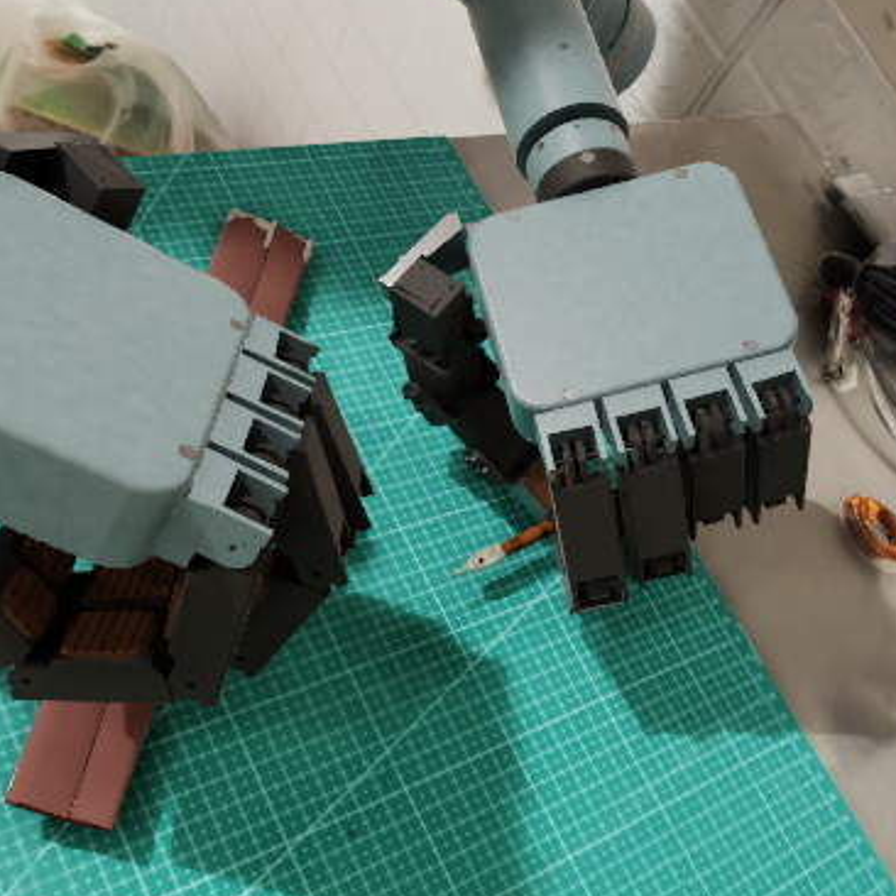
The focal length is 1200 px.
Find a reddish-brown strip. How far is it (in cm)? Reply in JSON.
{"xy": [74, 782], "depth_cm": 38.0}
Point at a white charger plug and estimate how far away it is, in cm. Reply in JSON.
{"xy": [884, 241], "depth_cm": 71.8}
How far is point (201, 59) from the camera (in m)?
1.522
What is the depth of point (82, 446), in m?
0.285
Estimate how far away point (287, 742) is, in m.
0.433
